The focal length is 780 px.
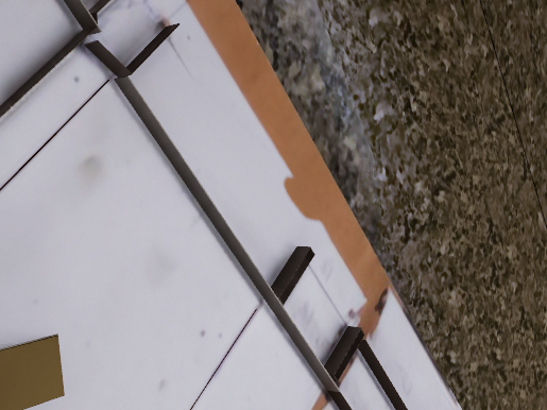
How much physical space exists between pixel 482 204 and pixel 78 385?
37.5cm

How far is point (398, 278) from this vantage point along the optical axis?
50.1cm

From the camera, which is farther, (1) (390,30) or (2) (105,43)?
(1) (390,30)

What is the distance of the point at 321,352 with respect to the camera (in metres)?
0.41

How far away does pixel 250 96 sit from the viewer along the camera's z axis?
37.5 centimetres

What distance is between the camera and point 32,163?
11.24 inches

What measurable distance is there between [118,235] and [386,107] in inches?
9.16

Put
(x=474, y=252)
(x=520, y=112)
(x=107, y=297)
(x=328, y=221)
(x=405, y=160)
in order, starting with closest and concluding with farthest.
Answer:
1. (x=107, y=297)
2. (x=328, y=221)
3. (x=405, y=160)
4. (x=474, y=252)
5. (x=520, y=112)

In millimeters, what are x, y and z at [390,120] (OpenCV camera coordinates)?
(73, -53, 496)

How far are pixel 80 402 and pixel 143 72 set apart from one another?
0.14 metres

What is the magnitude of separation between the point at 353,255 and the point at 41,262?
0.651ft

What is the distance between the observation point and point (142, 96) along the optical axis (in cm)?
32.6

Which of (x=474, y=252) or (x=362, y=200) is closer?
(x=362, y=200)

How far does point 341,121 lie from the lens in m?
0.46

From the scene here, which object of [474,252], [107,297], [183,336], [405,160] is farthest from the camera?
[474,252]

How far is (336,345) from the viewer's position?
425 millimetres

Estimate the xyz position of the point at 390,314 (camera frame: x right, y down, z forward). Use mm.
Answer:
(68, 65, 465)

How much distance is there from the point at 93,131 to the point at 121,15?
0.165ft

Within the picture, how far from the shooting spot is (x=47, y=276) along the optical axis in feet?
0.95

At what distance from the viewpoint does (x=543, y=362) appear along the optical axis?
26.24 inches

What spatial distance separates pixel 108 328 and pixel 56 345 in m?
0.03

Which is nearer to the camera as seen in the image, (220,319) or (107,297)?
(107,297)

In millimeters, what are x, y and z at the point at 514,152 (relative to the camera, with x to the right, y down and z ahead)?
(189, -41, 629)
